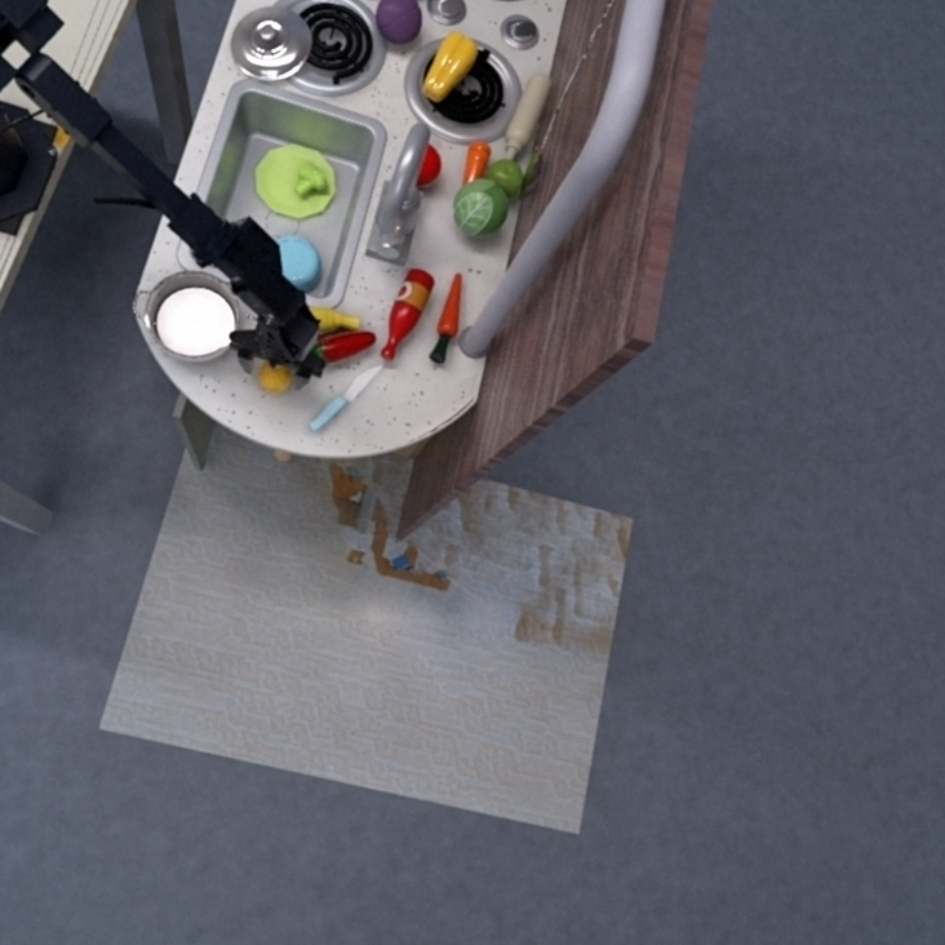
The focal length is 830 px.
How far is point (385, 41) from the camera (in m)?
1.028
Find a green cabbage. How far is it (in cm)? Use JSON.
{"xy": [470, 205], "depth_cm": 94.1}
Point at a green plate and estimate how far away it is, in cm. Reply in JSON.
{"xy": [271, 180], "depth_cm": 103.8}
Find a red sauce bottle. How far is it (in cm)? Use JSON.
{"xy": [422, 285], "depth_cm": 93.7}
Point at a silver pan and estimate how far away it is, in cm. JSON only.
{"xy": [173, 320], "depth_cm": 91.3}
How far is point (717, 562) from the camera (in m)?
1.523
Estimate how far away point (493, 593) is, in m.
1.438
